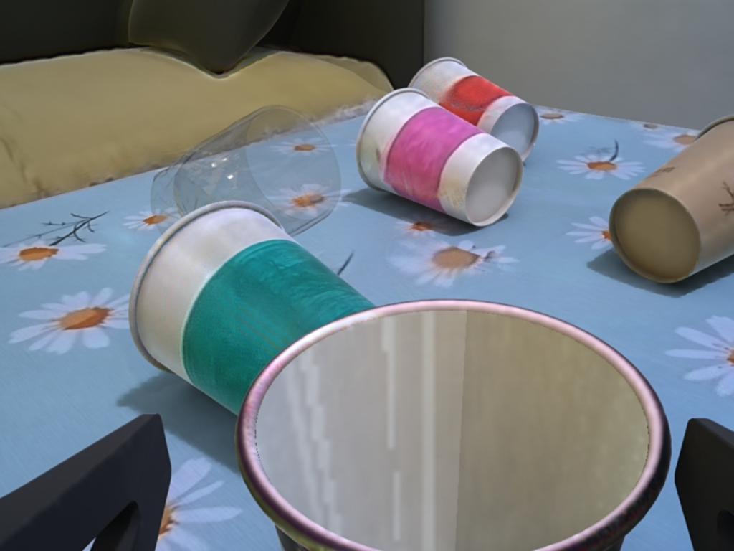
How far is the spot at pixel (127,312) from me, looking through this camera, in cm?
34.4
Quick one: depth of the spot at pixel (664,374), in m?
0.280
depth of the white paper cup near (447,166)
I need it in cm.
40.7
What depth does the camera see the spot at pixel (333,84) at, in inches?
42.4
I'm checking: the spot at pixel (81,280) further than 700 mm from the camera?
no
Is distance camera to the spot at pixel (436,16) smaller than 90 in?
yes
